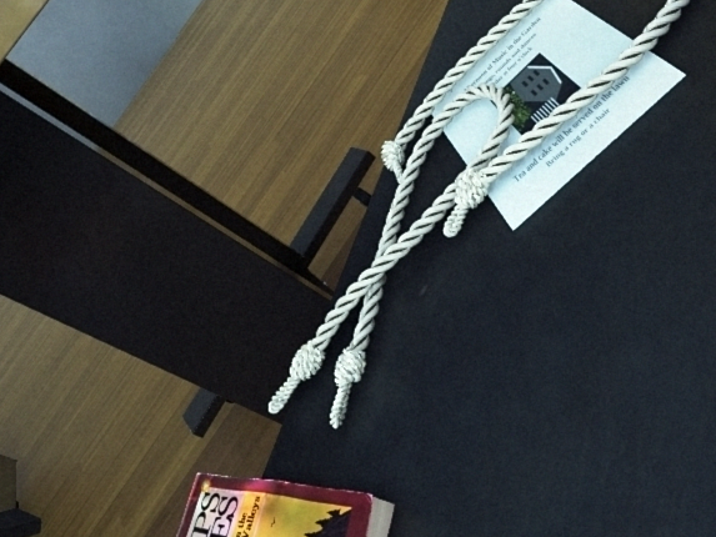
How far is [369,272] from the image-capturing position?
1.524ft

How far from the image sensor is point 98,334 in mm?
683

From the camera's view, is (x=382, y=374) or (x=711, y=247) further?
(x=382, y=374)

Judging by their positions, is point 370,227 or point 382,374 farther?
point 370,227

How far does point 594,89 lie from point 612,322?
0.514 feet

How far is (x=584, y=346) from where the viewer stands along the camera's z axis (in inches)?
13.28

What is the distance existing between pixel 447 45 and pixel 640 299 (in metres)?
0.337

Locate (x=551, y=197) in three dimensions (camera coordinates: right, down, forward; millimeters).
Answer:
(115, -42, 407)

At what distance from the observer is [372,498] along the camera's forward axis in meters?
0.364

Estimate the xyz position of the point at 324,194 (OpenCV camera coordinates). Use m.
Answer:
(-0.066, -0.152, 1.445)

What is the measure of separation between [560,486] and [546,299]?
0.103 metres

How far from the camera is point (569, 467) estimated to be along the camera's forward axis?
310mm

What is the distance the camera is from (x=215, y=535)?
17.82 inches

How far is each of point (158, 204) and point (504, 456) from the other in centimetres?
44.4

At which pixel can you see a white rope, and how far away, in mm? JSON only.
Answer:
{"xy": [311, 364], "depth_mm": 473}

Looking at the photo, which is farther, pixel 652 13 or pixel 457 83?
pixel 457 83

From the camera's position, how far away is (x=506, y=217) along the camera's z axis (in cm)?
42.3

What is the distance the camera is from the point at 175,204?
0.675 meters
